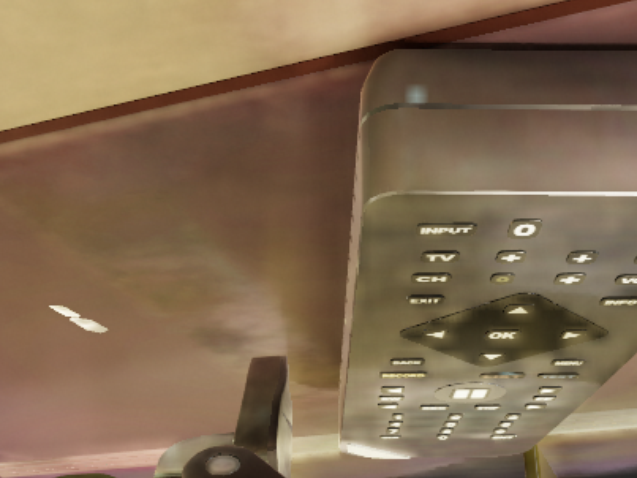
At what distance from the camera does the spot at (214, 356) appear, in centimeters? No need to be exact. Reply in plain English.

Looking through the camera, the spot at (214, 356) is about 24 centimetres away.

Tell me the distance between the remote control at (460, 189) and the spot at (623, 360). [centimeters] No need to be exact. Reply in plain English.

The segment joining the remote control at (460, 189) and the spot at (623, 360) has a length of 8 centimetres.

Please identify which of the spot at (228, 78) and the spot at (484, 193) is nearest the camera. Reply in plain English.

Of the spot at (484, 193) and the spot at (228, 78), the one nearer the lens is the spot at (484, 193).

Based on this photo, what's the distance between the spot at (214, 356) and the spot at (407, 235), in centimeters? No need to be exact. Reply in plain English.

Straight-line distance, the spot at (214, 356) to the spot at (407, 235): 14 centimetres.

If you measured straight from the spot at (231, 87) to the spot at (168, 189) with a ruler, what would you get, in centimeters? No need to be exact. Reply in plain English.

Straight-line distance, the spot at (231, 87) to the spot at (168, 189): 3 centimetres.

